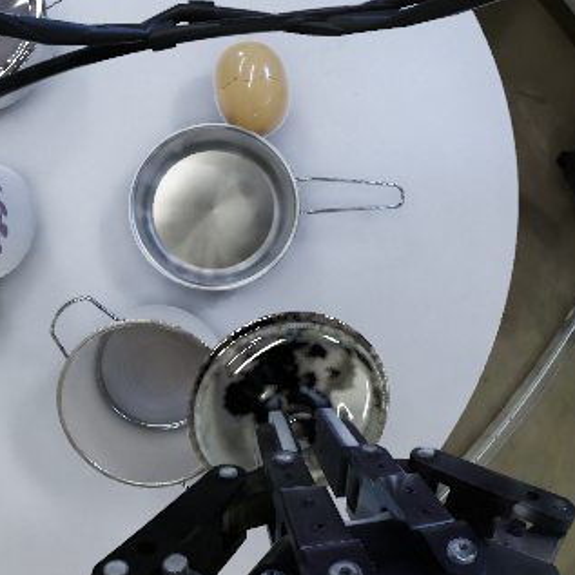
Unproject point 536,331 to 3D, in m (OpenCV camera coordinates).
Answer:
(0.865, 0.115, 1.209)

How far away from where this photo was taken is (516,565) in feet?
0.217

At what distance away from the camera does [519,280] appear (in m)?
1.169

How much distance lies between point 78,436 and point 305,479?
0.148 m

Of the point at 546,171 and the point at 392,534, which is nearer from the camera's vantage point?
the point at 392,534

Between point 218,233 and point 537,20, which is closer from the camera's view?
point 218,233

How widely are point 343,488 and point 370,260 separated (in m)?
0.174

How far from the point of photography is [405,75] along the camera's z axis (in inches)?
10.40

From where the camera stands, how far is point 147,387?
25.1 cm

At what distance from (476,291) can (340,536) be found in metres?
0.264

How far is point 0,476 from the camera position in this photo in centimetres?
23.4

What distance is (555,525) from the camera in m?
0.078

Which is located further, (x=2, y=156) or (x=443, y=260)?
(x=443, y=260)

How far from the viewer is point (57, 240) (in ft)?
0.754

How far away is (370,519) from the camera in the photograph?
0.088 m

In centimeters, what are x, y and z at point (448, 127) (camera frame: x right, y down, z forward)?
(12.4, -12.3, 27.5)

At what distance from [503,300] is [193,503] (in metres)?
0.295
